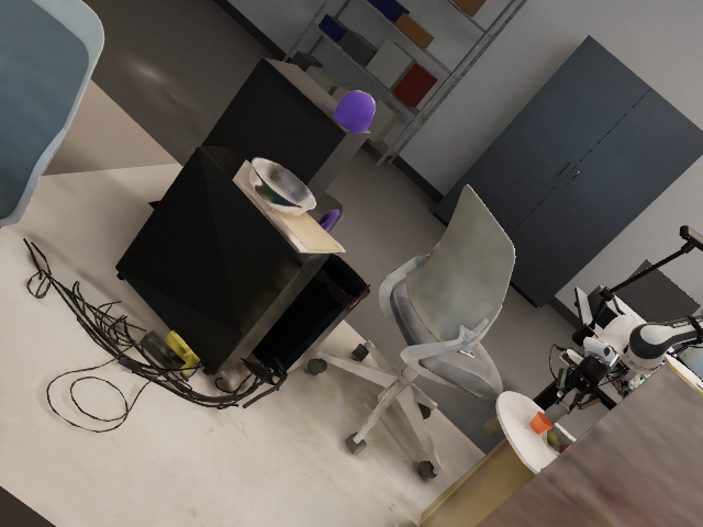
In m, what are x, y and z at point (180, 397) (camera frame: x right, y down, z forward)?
(-0.490, 0.386, 1.860)

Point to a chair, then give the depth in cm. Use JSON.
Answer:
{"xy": [471, 265], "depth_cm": 209.3}

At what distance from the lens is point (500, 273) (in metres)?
1.983

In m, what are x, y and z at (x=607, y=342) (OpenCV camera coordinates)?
(0.736, 0.225, 1.858)

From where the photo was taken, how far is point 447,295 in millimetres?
2160

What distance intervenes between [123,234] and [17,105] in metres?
1.240

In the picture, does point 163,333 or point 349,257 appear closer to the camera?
point 163,333

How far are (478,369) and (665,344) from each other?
0.664 m

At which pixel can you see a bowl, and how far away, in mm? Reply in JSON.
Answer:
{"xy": [267, 176], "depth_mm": 2018}

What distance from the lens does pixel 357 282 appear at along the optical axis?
2271 millimetres

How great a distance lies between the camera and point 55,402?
5.148 ft

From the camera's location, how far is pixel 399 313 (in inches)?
89.01

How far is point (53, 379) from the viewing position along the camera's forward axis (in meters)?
1.616

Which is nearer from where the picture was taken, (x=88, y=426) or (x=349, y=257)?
(x=88, y=426)

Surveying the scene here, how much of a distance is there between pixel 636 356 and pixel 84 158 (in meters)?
2.061

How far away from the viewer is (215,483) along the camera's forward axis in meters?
1.705

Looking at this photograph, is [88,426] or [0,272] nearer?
[88,426]

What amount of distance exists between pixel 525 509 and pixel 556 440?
0.359 m

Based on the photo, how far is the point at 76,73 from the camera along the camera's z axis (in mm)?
1092
